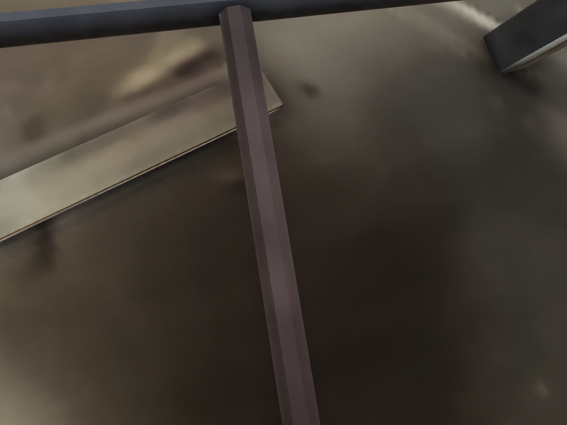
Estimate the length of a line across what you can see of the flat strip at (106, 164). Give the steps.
Physical size ~ 1.9 cm
Edge pixels: (95, 138), (116, 186)
Apparent size = sqrt((116 - 95)**2 + (186 - 138)**2) = 52 px
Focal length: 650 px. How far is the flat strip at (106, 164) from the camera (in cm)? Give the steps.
Distance from the camera = focal length * physical size / apparent size = 650 * 1.9 / 52 = 23.8 cm
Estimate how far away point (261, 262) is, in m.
0.14
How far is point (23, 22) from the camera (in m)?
0.15
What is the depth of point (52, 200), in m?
0.21
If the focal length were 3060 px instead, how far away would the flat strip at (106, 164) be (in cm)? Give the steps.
Distance from the camera = focal length * physical size / apparent size = 3060 * 1.9 / 52 = 111.8 cm
